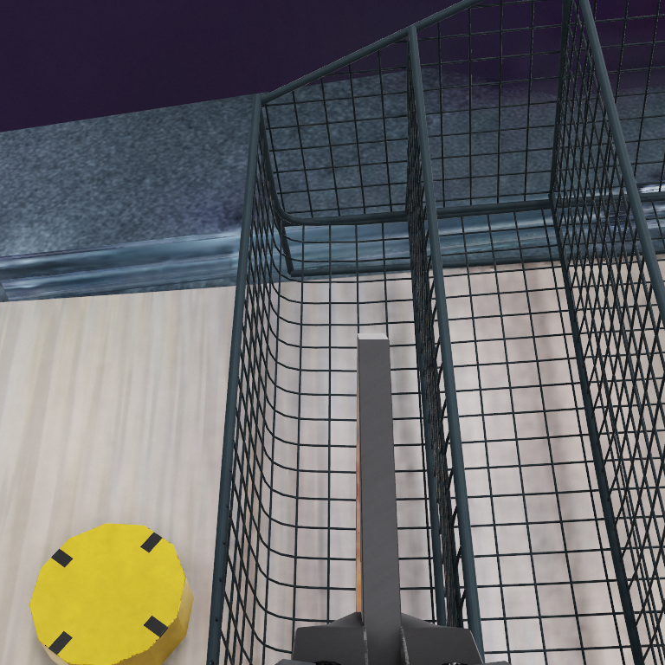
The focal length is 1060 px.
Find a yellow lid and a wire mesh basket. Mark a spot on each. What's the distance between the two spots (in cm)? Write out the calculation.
Yellow lid: at (100, 613), depth ≈ 41.4 cm
Wire mesh basket: at (423, 338), depth ≈ 40.2 cm
Gap across the image ≈ 16.5 cm
Depth gap = 41.4 - 40.2 = 1.2 cm
Straight-line distance = √(gap across the image² + depth gap²) = √(16.5² + 1.2²) = 16.5 cm
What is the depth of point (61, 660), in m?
0.408
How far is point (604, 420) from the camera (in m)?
0.391
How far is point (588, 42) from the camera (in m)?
0.388
